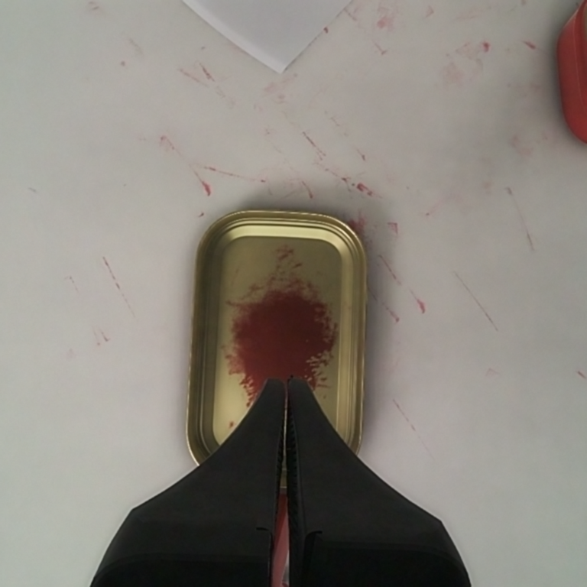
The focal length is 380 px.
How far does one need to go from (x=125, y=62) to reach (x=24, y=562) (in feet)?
0.86

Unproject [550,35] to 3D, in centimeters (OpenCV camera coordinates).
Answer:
(14.3, -14.3, 20.9)

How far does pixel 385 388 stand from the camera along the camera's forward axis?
0.645 ft

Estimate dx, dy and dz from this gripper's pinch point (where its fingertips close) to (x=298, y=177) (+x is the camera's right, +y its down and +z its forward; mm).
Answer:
(5, -98, 80)

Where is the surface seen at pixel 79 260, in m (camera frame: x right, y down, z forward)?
(-0.112, -0.017, 0.197)

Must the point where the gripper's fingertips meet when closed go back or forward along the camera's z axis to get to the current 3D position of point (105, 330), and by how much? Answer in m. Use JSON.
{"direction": "forward", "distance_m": 0.074}

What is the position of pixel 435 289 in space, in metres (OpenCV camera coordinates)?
(0.075, -0.002, 0.200)

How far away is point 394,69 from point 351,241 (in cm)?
9.9

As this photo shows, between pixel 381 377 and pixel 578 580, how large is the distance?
144mm

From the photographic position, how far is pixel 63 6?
0.669ft

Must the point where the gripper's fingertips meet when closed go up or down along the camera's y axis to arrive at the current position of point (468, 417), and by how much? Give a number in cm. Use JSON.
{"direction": "down", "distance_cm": 2.9}

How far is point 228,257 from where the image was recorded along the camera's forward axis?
0.20m

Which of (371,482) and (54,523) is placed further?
(54,523)

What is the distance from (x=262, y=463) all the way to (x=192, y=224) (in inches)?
5.95

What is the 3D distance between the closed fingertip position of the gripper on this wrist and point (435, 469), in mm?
119

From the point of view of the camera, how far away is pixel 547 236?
203mm

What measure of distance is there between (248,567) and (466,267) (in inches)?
7.43

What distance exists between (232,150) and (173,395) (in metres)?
0.13

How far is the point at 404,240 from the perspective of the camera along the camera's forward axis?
0.20m

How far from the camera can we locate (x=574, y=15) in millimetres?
197

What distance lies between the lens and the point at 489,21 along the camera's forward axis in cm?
20.9

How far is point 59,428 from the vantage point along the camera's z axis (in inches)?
7.55

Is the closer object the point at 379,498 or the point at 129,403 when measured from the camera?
the point at 379,498

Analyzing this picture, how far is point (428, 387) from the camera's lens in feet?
0.65
